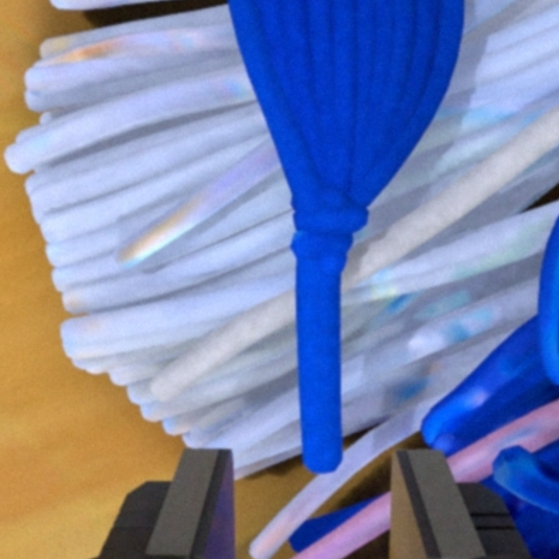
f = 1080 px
the spot at pixel [176, 255] camera depth (meters) = 0.199
true distance the spot at pixel [317, 546] to the spot at pixel [176, 255] (meters) = 0.071
measured distance the spot at pixel [235, 463] to the spot at pixel [450, 85] (meters) = 0.092
farther one between the spot at pixel [413, 205] and the spot at pixel [205, 439] = spot at pixel [205, 439]
3D dist the spot at pixel [280, 228] to the spot at pixel [205, 439] (meters) = 0.058
extra depth of the spot at pixel [235, 463] over the spot at pixel [450, 85] (meters) = 0.036
the spot at pixel [317, 546] distance from lens (meters) = 0.224
